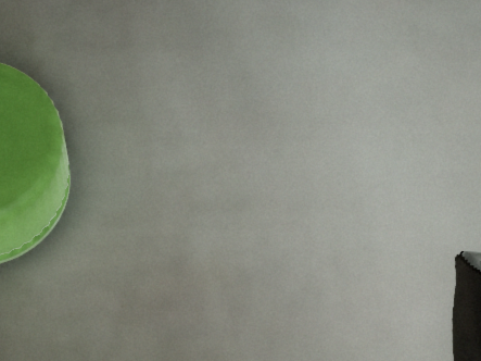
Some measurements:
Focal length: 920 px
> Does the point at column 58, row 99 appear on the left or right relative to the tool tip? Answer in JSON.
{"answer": "left"}
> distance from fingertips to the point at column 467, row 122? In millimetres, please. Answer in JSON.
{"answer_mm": 84}
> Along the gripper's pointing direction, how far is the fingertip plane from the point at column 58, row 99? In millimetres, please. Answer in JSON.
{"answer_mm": 64}
